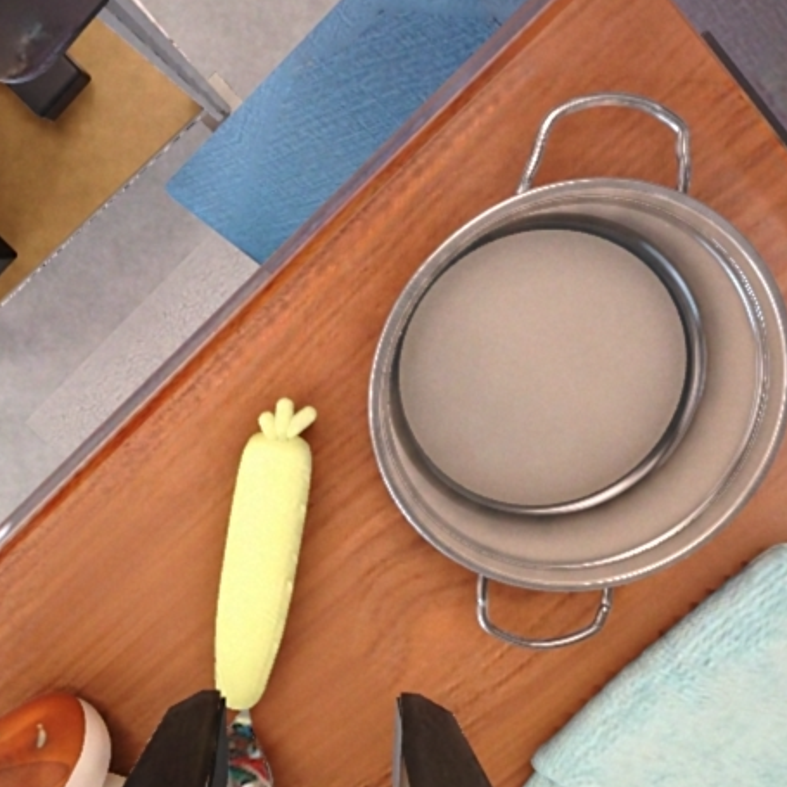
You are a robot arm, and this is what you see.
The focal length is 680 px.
Where does the light blue napkin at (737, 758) sit laterally compared with the fingertips? About 128 millimeters right, I think.
Under 120 millimeters from my fingertips to the spoon? Yes
How much more forward travel do the fingers need to be level with the surface at (742, 765)? 51 millimeters forward.
Would you need to slide right to line up with the silver metal bowl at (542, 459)? Yes
You're trying to reach the surface at (742, 765). Move left or right? Right!
